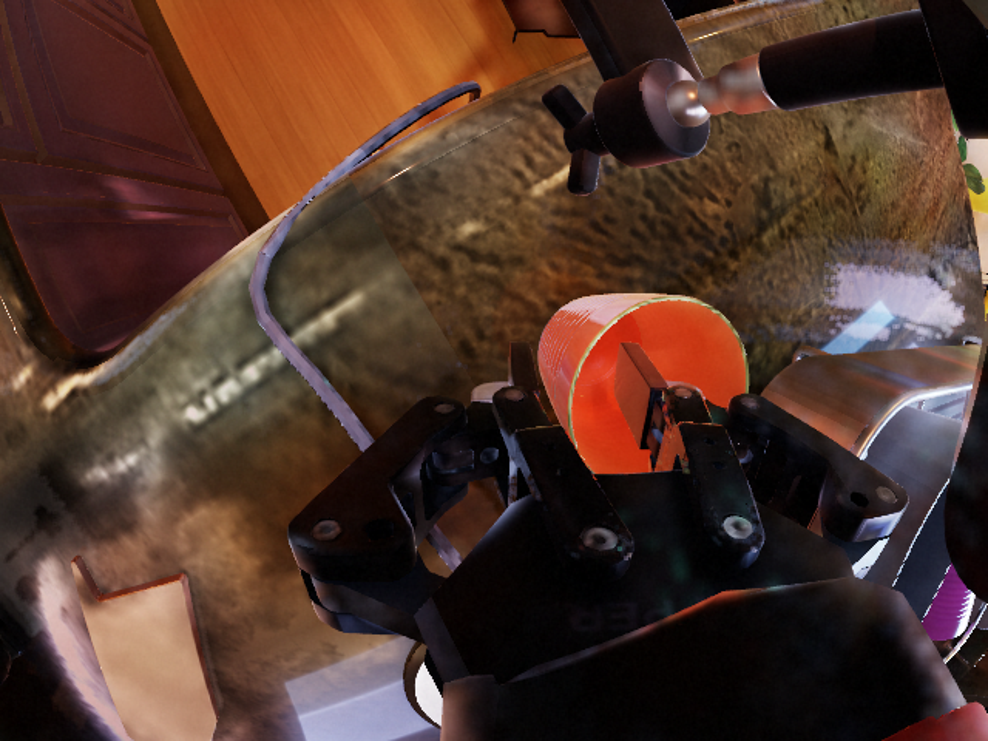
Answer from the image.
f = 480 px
left or right of the jaws: the point at (152,525)
(A) right (B) left
(B)

Please check if the fingers are aligned to the point at (440,145) within 0.05 m.
(A) No (B) Yes
(A)

Please tell me if, in the camera image, the end effector must shift up or down to be aimed at the long thin strip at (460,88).
(A) down (B) up
(B)

